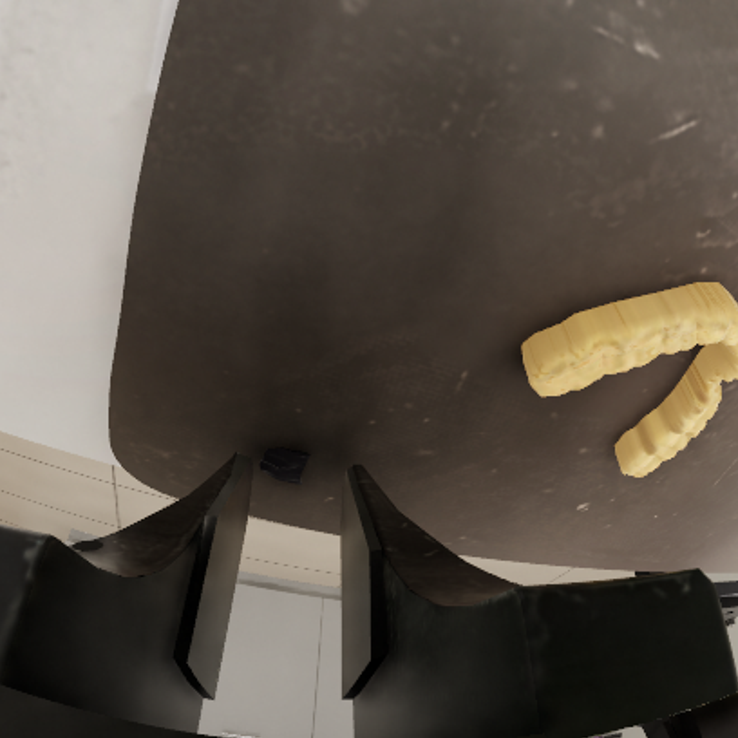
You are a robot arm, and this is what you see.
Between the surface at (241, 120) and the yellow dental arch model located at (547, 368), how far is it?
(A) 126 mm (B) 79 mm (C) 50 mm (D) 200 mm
B
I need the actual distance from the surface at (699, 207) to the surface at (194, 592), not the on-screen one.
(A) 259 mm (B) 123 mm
B
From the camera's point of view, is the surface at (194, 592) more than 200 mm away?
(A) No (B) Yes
A
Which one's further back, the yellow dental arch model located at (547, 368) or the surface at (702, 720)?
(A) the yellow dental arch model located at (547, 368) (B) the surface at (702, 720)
B
